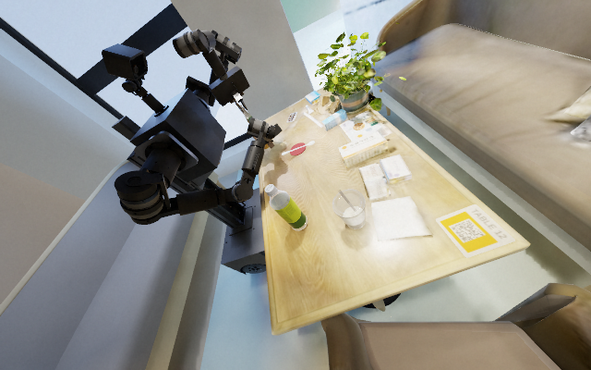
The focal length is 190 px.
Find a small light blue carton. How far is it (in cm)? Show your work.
Position in the image: (330, 125)
Endpoints: (323, 126), (346, 112)
Size in pixels = √((346 - 323)² + (126 - 112)²) = 27 px
Actual size ≈ 12.2 cm
Depth = focal length × actual size / size in pixels = 190 × 12.2 / 27 = 85.9 cm
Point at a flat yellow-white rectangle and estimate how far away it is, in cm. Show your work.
Position in the image: (479, 228)
Endpoints: (466, 207), (483, 252)
Size in pixels = √((483 - 466)² + (252 - 207)²) = 48 px
Actual size ≈ 11.2 cm
Depth = focal length × actual size / size in pixels = 190 × 11.2 / 48 = 44.3 cm
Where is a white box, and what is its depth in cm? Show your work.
Position in the image: (358, 146)
Endpoints: (341, 158), (385, 140)
Size in pixels = √((385 - 341)² + (158 - 140)²) = 48 px
Actual size ≈ 16.3 cm
Depth = focal length × actual size / size in pixels = 190 × 16.3 / 48 = 64.5 cm
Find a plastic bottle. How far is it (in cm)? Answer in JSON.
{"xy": [299, 220], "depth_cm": 61.4}
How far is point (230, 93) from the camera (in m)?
0.82
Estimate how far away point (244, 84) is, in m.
0.83
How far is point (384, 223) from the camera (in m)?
0.54
